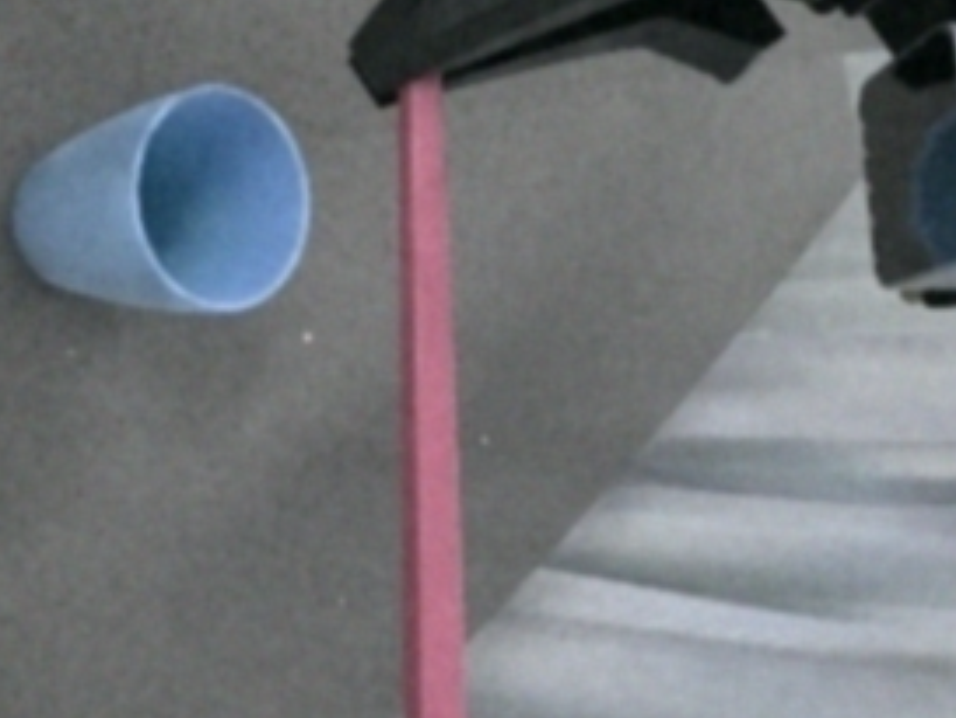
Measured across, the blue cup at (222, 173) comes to 2.8 inches.
